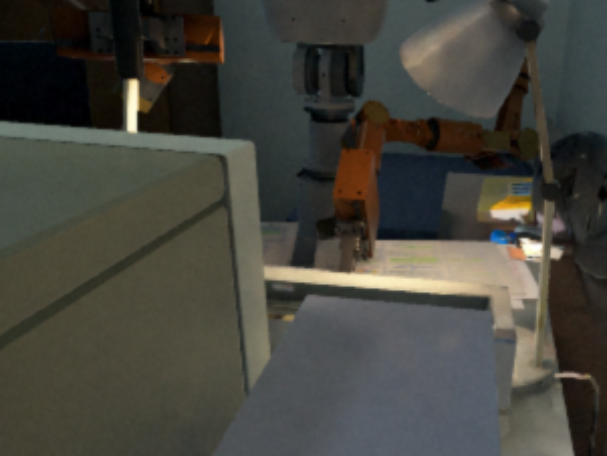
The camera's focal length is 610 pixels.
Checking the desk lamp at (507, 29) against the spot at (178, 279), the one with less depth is the spot at (178, 279).
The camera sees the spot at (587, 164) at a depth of 1.168 m.
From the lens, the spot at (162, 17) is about 0.626 m away.
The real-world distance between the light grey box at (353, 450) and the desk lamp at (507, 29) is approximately 0.433 m.
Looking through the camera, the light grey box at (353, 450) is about 0.302 m away.
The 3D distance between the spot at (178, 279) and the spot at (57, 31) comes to 0.390 m.
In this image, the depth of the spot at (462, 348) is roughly 0.391 m.
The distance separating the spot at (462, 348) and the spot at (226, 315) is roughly 0.160 m.
